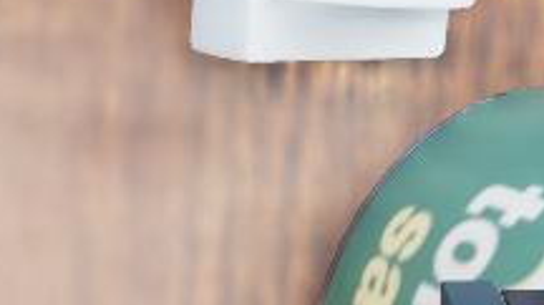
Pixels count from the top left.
What's the range from the camera to point 212,288?
Answer:
around 0.145 m
please estimate depth for point 290,71
Answer:
around 0.145 m
What depth does the camera see point 484,185 at?
Answer:
around 0.141 m
What is the depth value of point 419,180?
Answer:
around 0.148 m
Which is nearer to us in this shot, point 416,112 or point 278,49?
Answer:
point 278,49
From the camera's point of view, is point 467,207 more than 0.059 m away? (yes/no)
Answer:
yes
If you stretched a string from point 278,49 straight to point 484,185, how long would it be?
Answer:
around 0.036 m
